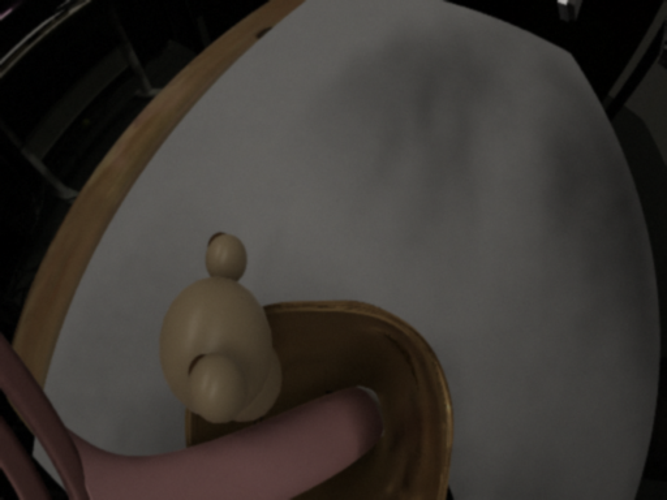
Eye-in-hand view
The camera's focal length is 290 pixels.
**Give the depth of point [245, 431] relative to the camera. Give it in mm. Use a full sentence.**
The camera depth at point [245, 431] is 59 millimetres.

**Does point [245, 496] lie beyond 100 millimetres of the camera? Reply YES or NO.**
NO

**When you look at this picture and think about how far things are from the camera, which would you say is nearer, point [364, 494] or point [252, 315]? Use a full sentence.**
In the comparison between point [364, 494] and point [252, 315], the closer to the camera is point [252, 315].

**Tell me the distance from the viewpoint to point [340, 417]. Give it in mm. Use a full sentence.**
Seen from the camera, point [340, 417] lies at a depth of 85 millimetres.

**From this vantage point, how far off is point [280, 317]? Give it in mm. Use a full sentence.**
The z-distance from the camera to point [280, 317] is 74 millimetres.

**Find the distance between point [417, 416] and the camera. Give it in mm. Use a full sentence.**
From where the picture was taken, point [417, 416] is about 74 millimetres away.

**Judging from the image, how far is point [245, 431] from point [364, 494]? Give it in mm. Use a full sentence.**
Point [245, 431] and point [364, 494] sit about 63 millimetres from each other.

